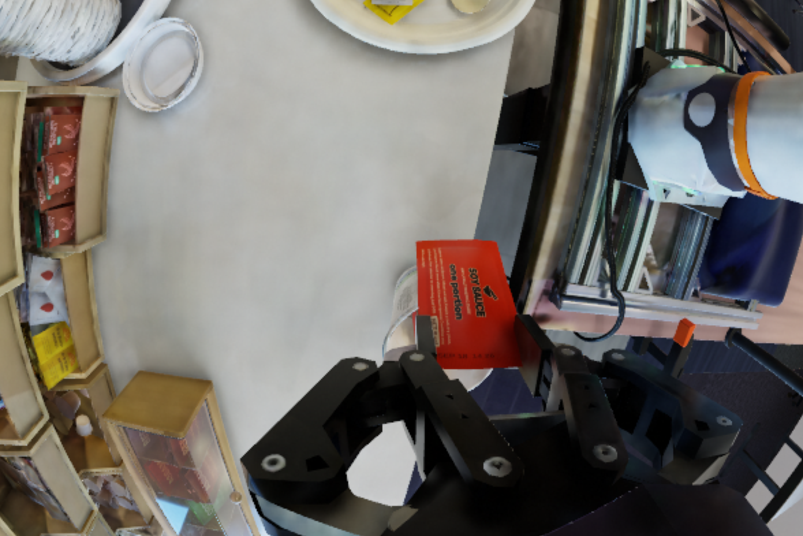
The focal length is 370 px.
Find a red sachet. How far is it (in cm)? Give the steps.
Pixel: (474, 291)
Edge pixels: (418, 307), (513, 301)
Size in the image = √((513 - 418)² + (307 - 301)²) = 95 px
True size ≈ 4.7 cm
Depth = focal length × true size / size in the image = 370 × 4.7 / 95 = 18.3 cm
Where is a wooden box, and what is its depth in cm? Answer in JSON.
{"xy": [167, 450], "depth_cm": 30.5}
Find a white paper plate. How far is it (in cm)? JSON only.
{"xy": [443, 26], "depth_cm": 27.3}
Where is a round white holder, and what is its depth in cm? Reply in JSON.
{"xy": [149, 8], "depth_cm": 20.9}
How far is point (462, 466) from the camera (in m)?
0.07
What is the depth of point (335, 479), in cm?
6.9
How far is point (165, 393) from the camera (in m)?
0.34
